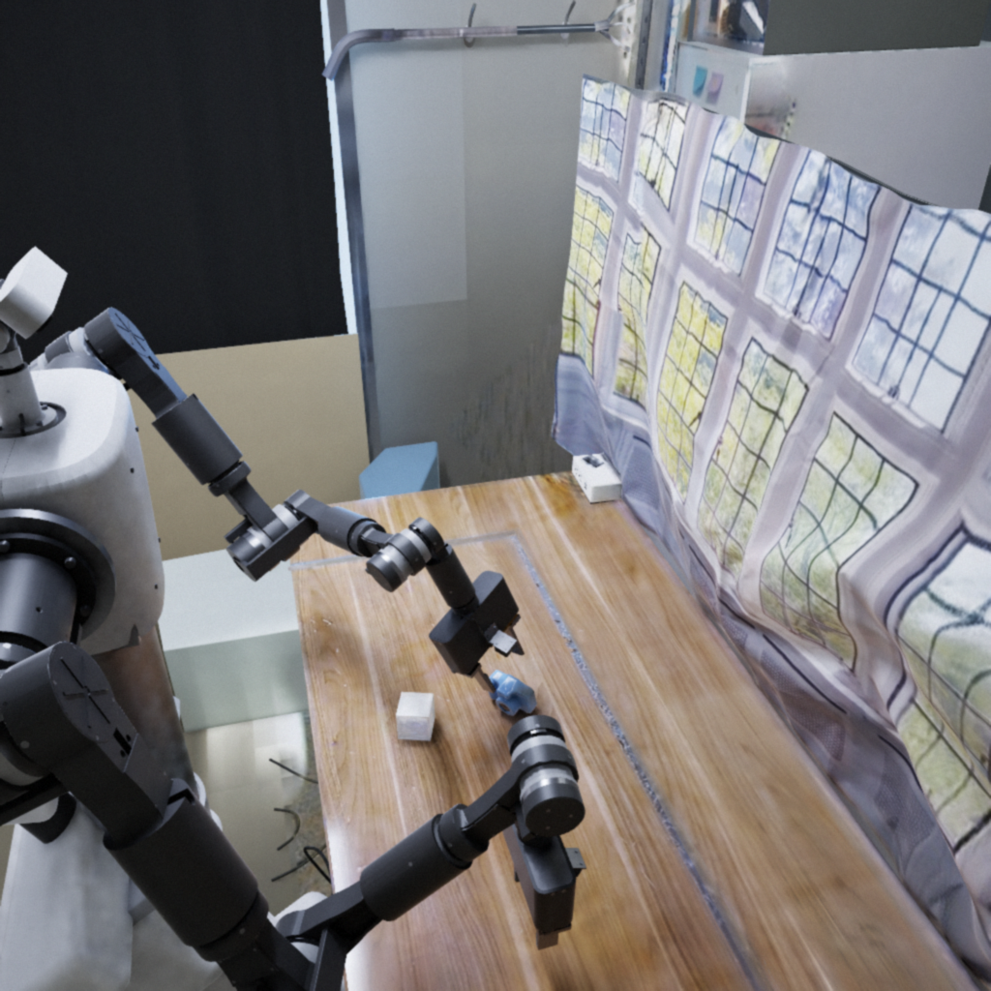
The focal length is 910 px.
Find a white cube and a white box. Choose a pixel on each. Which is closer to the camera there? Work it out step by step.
White cube: at (422, 711), depth ~ 141.1 cm
White box: at (597, 473), depth ~ 203.3 cm
Depths: 141.1 < 203.3
Answer: white cube
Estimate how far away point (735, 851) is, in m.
1.255
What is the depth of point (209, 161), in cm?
265.0
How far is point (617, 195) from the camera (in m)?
1.758
